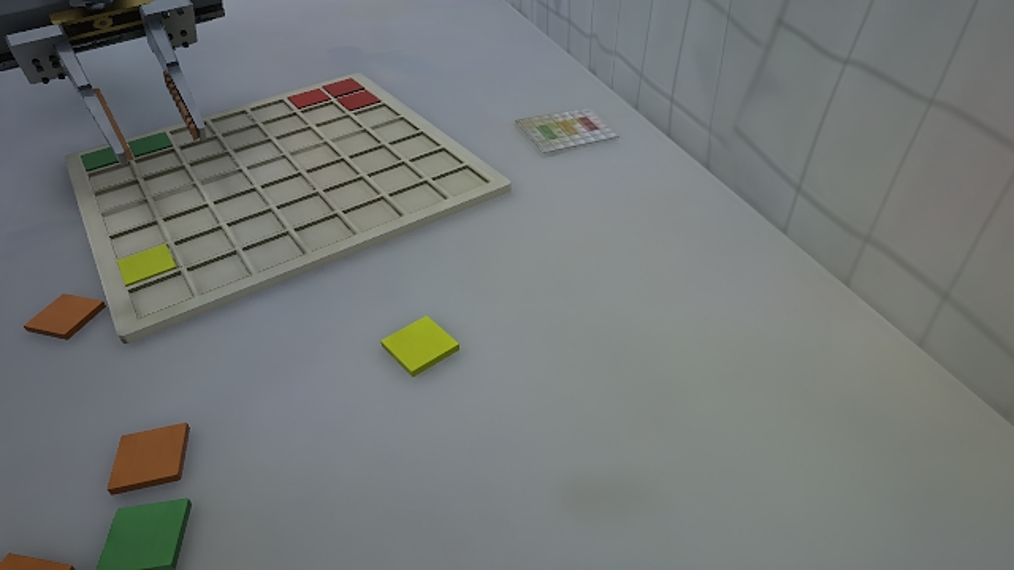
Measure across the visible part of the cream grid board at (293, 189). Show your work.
Real size: about 21.5 cm
Opposite edges: (92, 250), (456, 141)
Size in pixels = sqrt((456 - 92)^2 + (250 - 141)^2) = 380 px
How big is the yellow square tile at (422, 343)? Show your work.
Real size: about 2.5 cm
Opposite edges: (396, 359), (444, 331)
Size in pixels = sqrt((444 - 396)^2 + (359 - 331)^2) = 56 px
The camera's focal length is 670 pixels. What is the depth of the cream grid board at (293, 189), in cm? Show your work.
Distance = focal length * real size / size in pixels = 670 * 21.5 / 380 = 37.9 cm
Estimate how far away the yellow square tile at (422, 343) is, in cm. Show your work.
Distance = focal length * real size / size in pixels = 670 * 2.5 / 56 = 29.9 cm
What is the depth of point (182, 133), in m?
0.47
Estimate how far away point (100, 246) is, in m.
0.36
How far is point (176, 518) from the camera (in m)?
0.23
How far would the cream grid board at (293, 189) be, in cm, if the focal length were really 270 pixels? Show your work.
Distance = focal length * real size / size in pixels = 270 * 21.5 / 380 = 15.3 cm
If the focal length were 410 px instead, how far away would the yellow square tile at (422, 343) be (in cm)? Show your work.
Distance = focal length * real size / size in pixels = 410 * 2.5 / 56 = 18.3 cm
